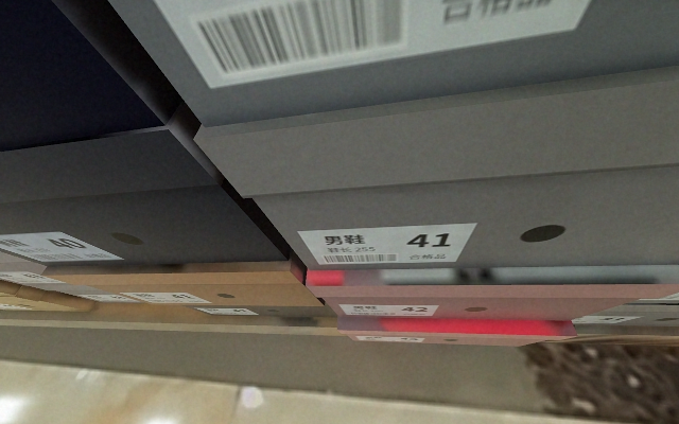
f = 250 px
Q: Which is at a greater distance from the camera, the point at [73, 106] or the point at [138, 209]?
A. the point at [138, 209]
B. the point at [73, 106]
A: A.
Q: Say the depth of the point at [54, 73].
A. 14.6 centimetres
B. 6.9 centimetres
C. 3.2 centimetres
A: B.
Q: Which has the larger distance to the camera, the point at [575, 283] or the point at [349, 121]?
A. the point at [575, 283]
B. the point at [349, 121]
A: A.
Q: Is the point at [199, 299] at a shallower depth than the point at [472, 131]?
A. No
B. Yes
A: A.
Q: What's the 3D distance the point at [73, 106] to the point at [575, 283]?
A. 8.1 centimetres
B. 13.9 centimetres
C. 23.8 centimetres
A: C.
